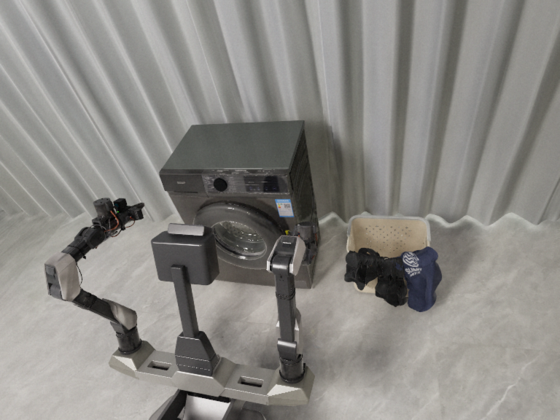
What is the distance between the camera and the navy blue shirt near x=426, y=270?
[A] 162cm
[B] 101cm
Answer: A
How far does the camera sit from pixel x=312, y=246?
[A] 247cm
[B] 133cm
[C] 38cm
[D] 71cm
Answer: B
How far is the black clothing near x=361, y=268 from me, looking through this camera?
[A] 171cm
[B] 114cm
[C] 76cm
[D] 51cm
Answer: A
